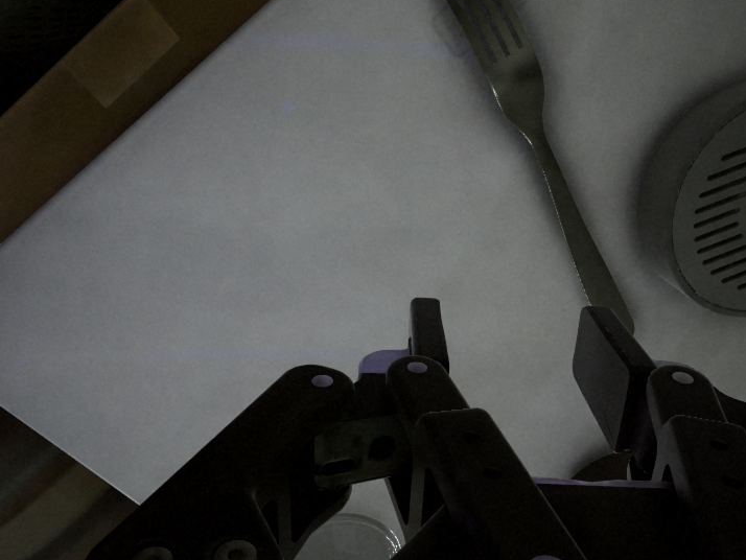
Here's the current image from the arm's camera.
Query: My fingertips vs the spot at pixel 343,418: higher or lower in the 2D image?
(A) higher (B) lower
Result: A
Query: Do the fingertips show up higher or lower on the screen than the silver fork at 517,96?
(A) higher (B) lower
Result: B
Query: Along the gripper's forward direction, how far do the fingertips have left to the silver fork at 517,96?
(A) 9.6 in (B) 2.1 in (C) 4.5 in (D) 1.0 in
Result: C
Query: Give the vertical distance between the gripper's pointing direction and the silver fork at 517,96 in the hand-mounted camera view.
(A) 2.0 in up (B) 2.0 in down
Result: A
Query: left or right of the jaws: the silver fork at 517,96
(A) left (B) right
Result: B
